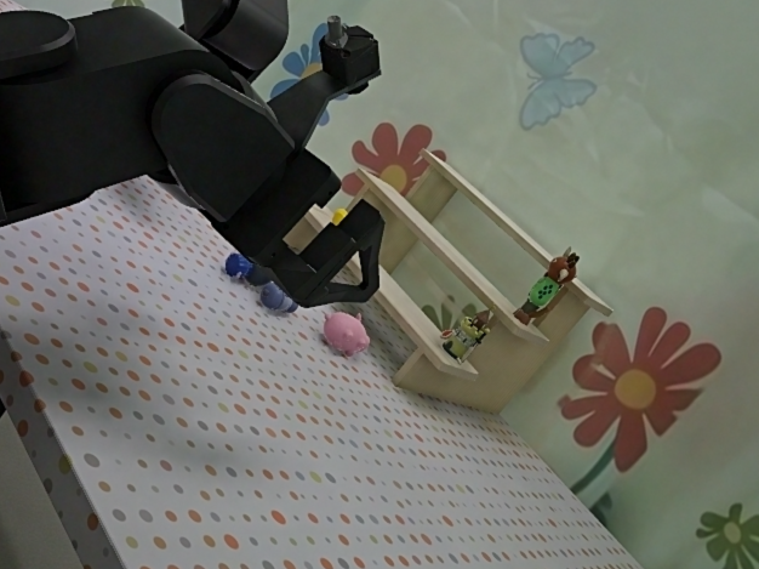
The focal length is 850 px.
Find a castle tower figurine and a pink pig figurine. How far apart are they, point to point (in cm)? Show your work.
Castle tower figurine: pixel (468, 336), depth ≈ 80.1 cm
Pink pig figurine: pixel (357, 340), depth ≈ 76.9 cm
Offset in the image plane ≈ 10.3 cm
Depth offset = 80.1 - 76.9 = 3.2 cm
Straight-line distance = √(offset in the image plane² + depth offset²) = √(10.3² + 3.2²) = 10.8 cm
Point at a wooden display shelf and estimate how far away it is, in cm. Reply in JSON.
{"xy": [445, 379], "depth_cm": 83.8}
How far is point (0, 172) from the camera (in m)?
0.37
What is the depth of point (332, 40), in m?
0.47
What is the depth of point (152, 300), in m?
0.60
